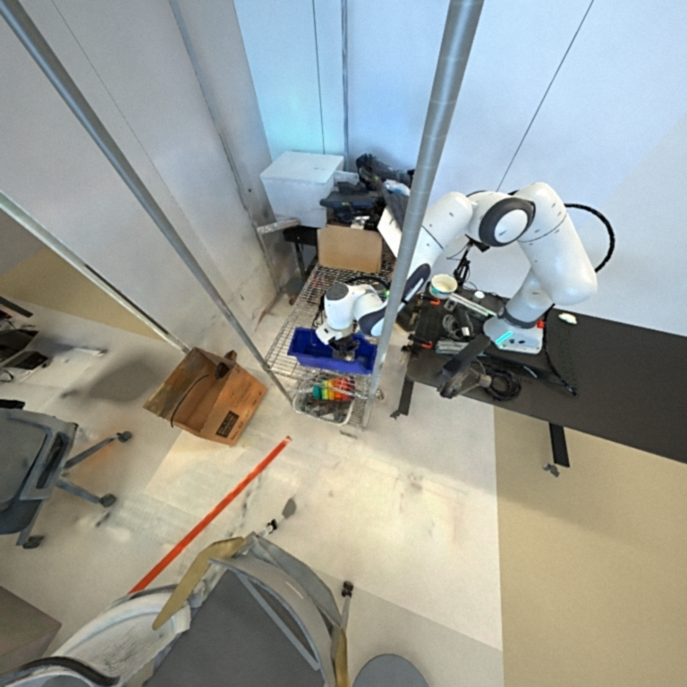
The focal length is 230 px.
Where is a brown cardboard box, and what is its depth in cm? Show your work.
Position in the image: (362, 256)
Edge pixels: (317, 236), (383, 247)
Size in the image = √((383 - 317)² + (247 - 236)²) = 67 px
Physical size ≈ 38.0 cm
Distance from the camera = focal length · physical size / size in the image = 230 · 38.0 / 67 = 130.4 cm
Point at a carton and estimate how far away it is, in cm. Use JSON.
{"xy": [216, 407], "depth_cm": 123.6}
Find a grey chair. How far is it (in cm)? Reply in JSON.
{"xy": [283, 637], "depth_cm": 73.6}
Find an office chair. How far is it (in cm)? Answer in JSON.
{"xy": [50, 442], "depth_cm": 110.3}
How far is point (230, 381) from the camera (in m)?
1.285
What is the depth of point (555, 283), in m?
0.636
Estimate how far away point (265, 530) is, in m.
1.057
